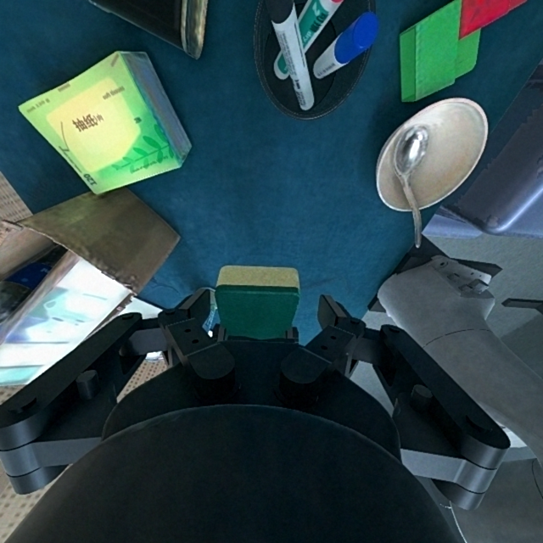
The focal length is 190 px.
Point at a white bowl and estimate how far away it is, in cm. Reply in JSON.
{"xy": [461, 121], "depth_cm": 22.1}
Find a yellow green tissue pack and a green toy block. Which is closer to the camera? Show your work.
Yellow green tissue pack: pixel (115, 136), depth ≈ 21.5 cm
Green toy block: pixel (419, 50), depth ≈ 18.9 cm
Depths: 18.9 < 21.5
Closer: green toy block
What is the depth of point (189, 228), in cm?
35.3
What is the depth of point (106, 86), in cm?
18.9
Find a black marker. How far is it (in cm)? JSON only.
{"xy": [292, 46], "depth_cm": 15.4}
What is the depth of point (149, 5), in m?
0.16
